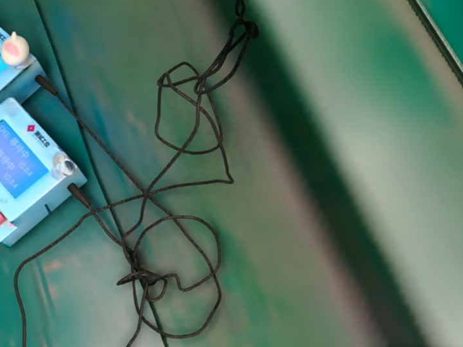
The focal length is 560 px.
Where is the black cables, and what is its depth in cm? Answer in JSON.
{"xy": [211, 73], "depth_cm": 41.3}
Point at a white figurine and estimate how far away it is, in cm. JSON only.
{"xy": [13, 50], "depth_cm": 51.8}
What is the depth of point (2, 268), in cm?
52.3
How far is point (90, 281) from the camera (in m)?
0.518
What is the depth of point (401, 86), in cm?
60.1
